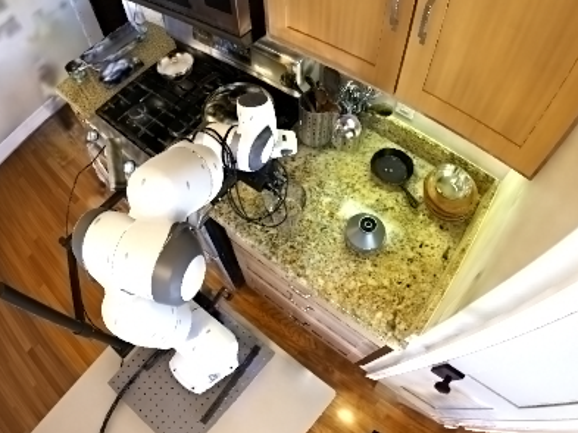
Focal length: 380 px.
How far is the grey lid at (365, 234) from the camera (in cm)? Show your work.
Real size ~ 13.0 cm
Endpoints: (350, 218), (379, 248)
Apparent size = sqrt((379 - 350)**2 + (248 - 218)**2) = 42 px
Distance = focal length * real size / apparent size = 380 * 13.0 / 42 = 117.6 cm
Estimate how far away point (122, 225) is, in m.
0.50
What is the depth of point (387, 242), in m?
1.17
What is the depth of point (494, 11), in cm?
51.1
